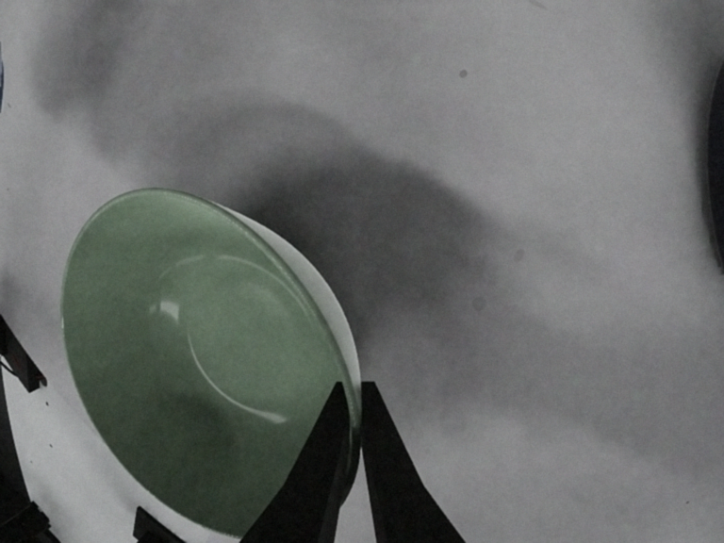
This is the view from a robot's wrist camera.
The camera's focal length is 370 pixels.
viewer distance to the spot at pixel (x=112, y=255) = 0.13 m
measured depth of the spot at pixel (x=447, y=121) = 0.14 m
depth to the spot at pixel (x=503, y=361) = 0.15 m
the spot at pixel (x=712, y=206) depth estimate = 0.10 m
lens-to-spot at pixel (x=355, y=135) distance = 0.15 m
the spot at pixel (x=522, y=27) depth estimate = 0.12 m
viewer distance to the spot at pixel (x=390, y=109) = 0.14 m
